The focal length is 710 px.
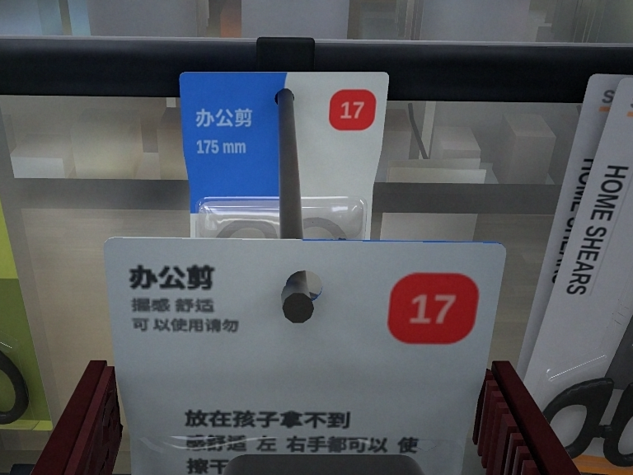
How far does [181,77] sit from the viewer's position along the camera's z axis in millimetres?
279

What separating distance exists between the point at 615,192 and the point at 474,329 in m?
0.169

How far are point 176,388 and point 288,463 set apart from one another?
86 millimetres

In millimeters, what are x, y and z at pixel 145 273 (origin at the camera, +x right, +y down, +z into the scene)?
(-36, 8, 149)

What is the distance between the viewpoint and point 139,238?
0.476 feet

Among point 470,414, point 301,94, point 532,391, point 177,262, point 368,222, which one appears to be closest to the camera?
point 177,262

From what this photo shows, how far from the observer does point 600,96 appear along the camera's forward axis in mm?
289

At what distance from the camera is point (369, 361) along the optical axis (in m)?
0.161

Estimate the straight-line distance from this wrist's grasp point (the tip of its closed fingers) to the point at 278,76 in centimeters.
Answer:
15.4

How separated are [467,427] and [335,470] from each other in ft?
0.327

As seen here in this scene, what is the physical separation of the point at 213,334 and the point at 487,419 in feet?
0.212

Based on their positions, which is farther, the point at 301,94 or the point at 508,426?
the point at 301,94

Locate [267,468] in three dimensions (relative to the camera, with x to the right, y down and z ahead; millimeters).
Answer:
(-5, 26, 79)

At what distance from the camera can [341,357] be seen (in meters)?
0.160

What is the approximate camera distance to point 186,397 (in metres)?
0.163

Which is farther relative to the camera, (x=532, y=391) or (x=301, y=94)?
(x=532, y=391)

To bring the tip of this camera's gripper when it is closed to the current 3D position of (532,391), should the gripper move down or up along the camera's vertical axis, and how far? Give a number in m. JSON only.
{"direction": "down", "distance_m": 0.037}

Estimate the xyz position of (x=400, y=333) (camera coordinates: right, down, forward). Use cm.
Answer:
(1.9, 2.1, 15.8)

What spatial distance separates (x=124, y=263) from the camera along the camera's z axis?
147 mm

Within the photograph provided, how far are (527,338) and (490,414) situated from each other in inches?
8.07

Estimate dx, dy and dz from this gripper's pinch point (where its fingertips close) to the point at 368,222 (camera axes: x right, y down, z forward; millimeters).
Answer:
(28, -46, 155)

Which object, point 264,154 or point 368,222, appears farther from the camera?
point 368,222

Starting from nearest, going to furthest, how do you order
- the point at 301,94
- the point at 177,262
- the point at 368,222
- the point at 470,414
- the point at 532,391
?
the point at 177,262
the point at 470,414
the point at 301,94
the point at 368,222
the point at 532,391

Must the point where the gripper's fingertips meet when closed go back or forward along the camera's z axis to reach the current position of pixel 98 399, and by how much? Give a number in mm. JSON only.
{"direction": "back", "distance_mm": 19}

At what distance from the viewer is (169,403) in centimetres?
16.3

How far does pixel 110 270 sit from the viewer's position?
148mm

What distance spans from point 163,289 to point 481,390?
3.01 inches
